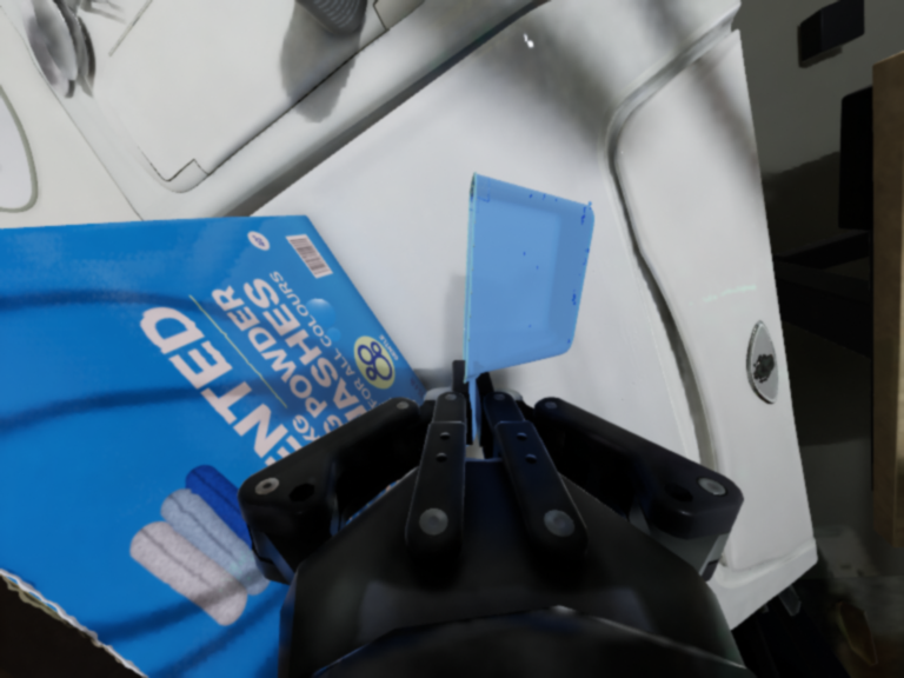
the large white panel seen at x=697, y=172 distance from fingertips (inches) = 10.0
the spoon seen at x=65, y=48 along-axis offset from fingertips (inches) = 6.6
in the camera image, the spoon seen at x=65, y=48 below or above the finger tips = above
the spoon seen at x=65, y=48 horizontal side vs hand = left
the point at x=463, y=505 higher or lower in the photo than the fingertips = lower
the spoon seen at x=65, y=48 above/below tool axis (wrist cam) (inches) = up by 8.7
